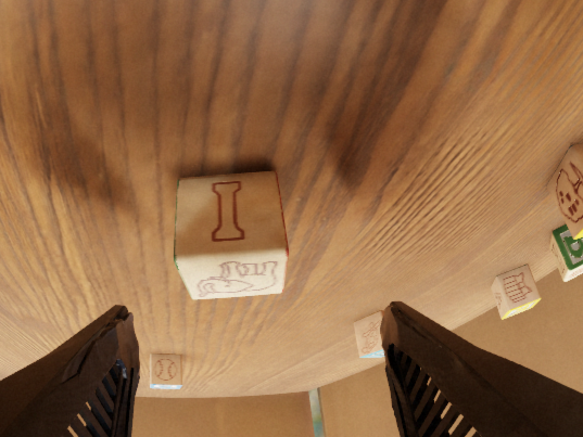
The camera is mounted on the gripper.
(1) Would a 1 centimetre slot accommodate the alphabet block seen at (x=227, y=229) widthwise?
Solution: No
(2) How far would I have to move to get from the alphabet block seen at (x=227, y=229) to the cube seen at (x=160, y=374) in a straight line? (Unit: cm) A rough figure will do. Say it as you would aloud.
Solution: Twenty-six centimetres
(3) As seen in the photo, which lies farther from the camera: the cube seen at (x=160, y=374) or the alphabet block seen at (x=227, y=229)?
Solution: The cube
